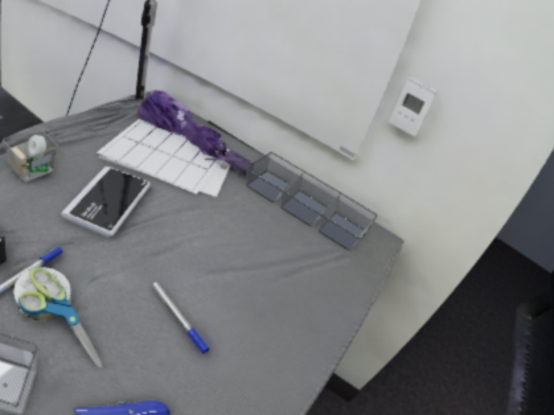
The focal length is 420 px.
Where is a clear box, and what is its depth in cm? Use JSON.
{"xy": [44, 161], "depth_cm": 87.4}
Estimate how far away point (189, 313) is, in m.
0.708
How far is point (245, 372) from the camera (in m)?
0.635
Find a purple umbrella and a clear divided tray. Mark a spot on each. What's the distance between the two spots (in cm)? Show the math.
Purple umbrella: at (161, 116), depth: about 114.6 cm
Clear divided tray: at (302, 193), depth: about 107.4 cm
Offset in the image plane: about 43.1 cm
Depth offset = 114.6 - 107.4 = 7.2 cm
Total distance = sqrt(offset in the image plane^2 + depth offset^2) = sqrt(43.1^2 + 7.2^2) = 43.7 cm
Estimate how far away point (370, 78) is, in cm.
90.0
